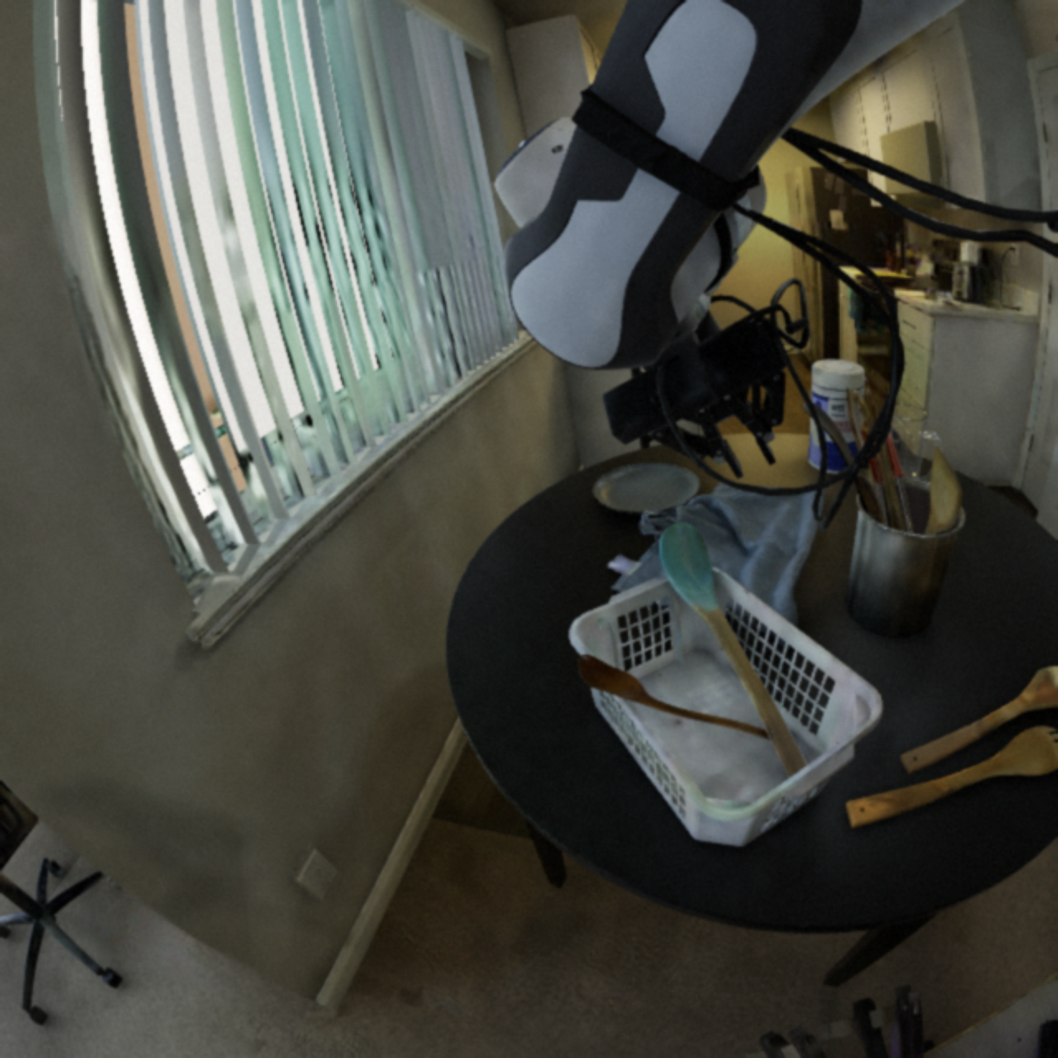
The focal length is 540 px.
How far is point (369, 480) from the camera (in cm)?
105.6
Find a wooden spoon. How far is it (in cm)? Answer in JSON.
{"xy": [1042, 691], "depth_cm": 40.3}
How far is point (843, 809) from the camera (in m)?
0.40
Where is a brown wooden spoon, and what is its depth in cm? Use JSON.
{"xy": [630, 690], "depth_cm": 42.3}
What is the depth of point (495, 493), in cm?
171.2
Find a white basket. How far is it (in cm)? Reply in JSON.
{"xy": [676, 751], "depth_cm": 50.8}
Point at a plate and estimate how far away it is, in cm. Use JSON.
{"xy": [645, 478], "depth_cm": 104.2}
